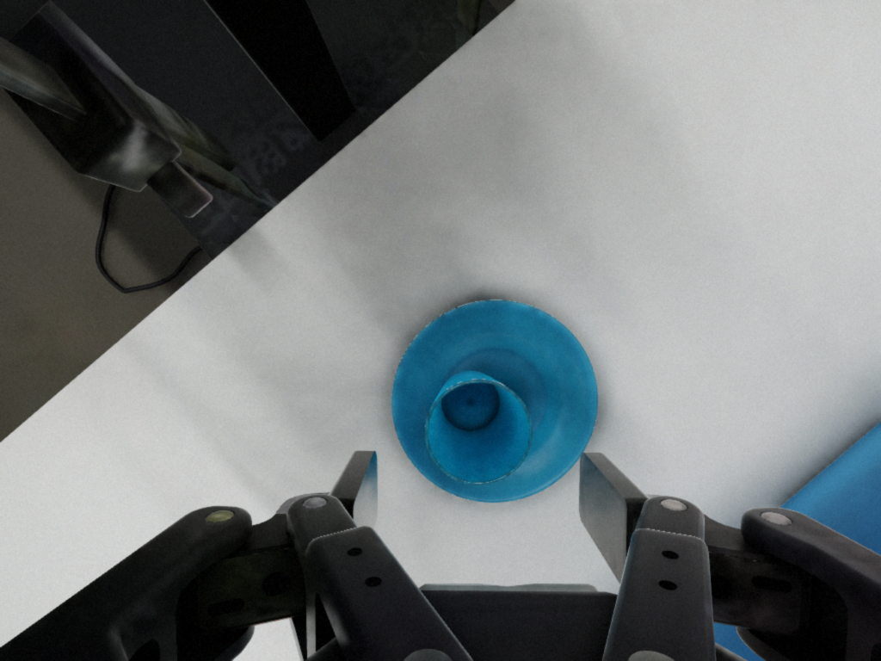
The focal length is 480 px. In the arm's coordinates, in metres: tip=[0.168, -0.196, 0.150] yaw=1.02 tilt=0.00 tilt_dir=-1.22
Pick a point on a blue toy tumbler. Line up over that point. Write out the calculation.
Blue toy tumbler: at (472, 426)
Spot straight below the gripper: (464, 412)
Offset right in the picture ≈ 0.005 m
Offset up in the picture ≈ -0.008 m
Picture right, in the arm's axes = (cos(yaw), sin(yaw)) = (cos(1.02), sin(1.02)) = (0.523, 0.852)
Picture up, in the arm's axes = (-sin(yaw), cos(yaw)) = (-0.852, 0.523)
Move = offset right · picture right + offset up · picture up = 0.005 · (0.523, 0.852) + (-0.008) · (-0.852, 0.523) = (0.009, 0.000) m
Goal = tip + move = (0.168, -0.196) + (0.009, 0.000) = (0.177, -0.196) m
Distance to move = √(0.009² + 0.000²) = 0.009 m
Lined up before the move (within 0.02 m)? 0.009 < 0.02, so yes
